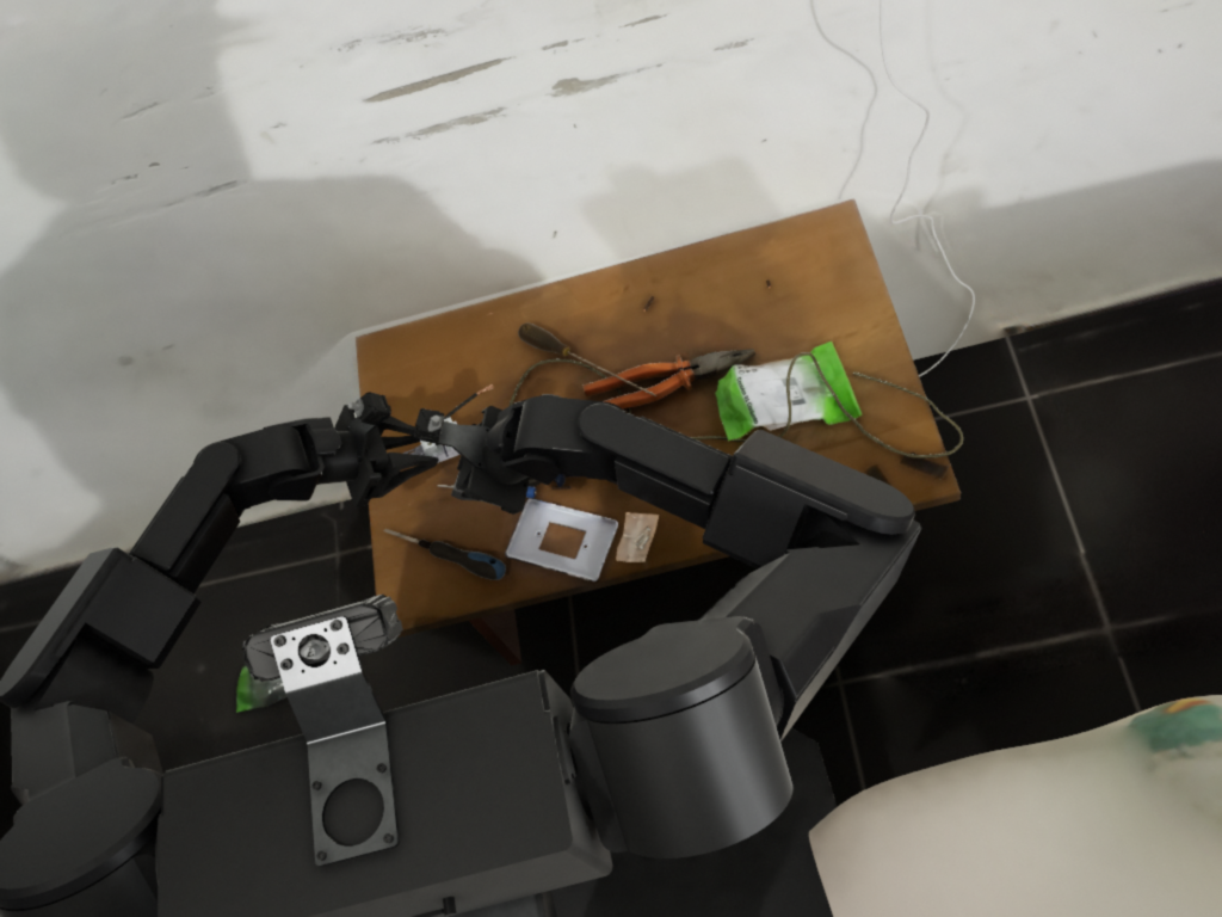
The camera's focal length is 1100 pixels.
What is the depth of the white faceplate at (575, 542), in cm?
136.1
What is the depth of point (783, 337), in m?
1.36
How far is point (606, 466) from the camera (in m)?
1.07
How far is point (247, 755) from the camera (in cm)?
70.2
